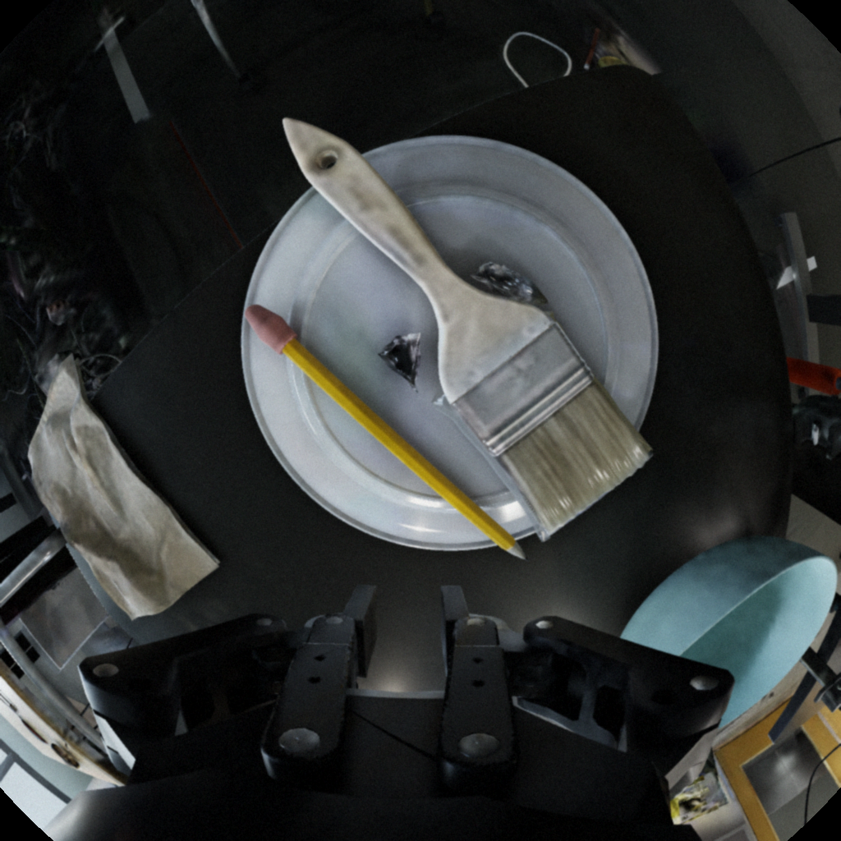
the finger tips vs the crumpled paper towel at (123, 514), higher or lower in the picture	lower
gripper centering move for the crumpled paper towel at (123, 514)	left 17.8 cm and up 2.1 cm
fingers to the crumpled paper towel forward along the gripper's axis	4.2 cm
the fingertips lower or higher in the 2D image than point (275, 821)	higher
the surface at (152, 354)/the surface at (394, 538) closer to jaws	the surface at (394, 538)
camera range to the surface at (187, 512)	18.5 cm
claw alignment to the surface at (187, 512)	left 12.6 cm and up 2.8 cm
